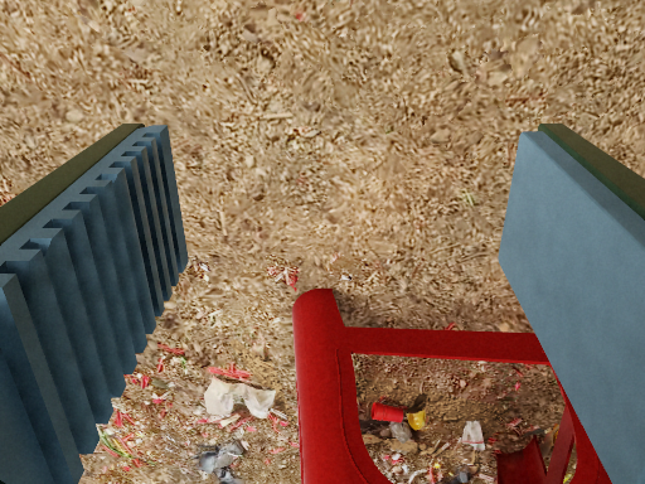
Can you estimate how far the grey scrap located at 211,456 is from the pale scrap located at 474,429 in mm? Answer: 300 mm
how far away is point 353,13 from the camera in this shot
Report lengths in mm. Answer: 371 mm
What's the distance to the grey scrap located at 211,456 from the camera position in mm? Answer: 601 mm
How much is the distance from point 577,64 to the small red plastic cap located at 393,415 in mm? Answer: 368 mm
